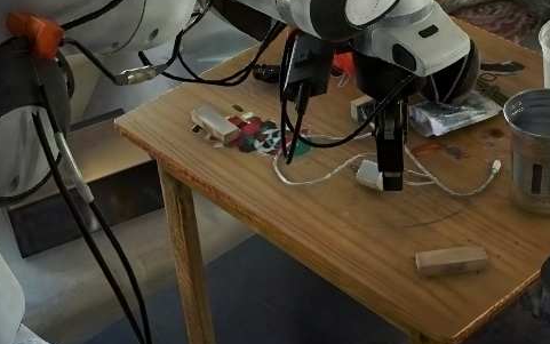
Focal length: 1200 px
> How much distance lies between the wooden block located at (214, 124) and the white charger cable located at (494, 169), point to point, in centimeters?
Around 37 centimeters.
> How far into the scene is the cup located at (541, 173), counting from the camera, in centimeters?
Around 134 centimeters.
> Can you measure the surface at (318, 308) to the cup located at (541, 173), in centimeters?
Around 79 centimeters.
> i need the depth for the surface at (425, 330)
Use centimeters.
Around 126 centimeters.
